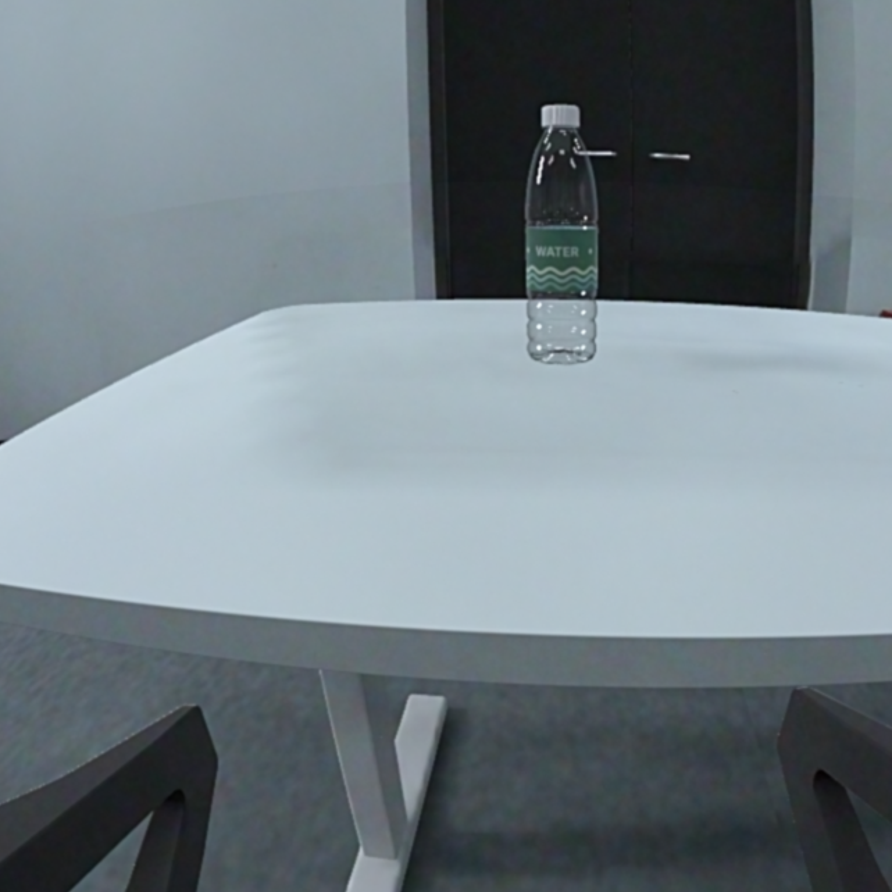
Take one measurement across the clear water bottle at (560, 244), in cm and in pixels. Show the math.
Physical size ≈ 6.0 cm
Edges: (526, 244), (597, 244)
Apparent size = 597 − 526 = 71 px
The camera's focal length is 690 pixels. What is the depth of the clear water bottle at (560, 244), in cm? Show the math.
Distance from the camera = focal length × physical size / apparent size = 690 × 6.0 / 71 = 58.3 cm
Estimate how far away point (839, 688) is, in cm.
118.2
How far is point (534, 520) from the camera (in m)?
0.33
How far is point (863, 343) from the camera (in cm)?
70.5
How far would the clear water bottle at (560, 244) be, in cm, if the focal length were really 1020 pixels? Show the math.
Distance from the camera = focal length × physical size / apparent size = 1020 × 6.0 / 71 = 86.2 cm
